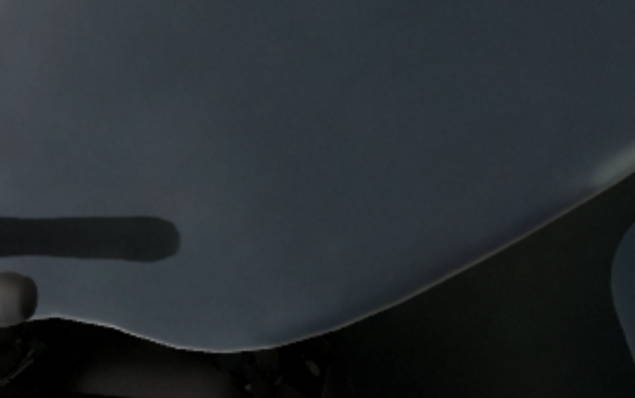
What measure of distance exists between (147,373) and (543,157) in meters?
0.752

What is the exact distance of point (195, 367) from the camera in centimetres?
86.4

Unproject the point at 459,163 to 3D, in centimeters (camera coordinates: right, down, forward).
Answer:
(2.6, -0.6, 16.8)

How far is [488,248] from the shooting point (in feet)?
0.571

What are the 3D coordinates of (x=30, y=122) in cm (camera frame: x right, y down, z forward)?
(-5.2, -1.4, 17.7)

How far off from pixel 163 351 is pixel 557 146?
737mm

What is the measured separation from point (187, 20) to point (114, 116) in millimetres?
23

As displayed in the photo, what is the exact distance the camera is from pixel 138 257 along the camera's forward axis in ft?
0.602

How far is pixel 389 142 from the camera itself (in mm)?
169

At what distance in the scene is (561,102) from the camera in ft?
0.530

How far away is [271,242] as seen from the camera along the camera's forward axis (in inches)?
7.03

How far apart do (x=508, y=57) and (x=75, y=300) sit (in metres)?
0.096

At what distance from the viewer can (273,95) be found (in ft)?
0.554

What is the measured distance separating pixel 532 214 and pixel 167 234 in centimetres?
6.9

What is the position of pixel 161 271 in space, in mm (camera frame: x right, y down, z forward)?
(-30, 14, 184)

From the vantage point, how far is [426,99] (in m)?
0.165

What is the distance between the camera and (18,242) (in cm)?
18.6
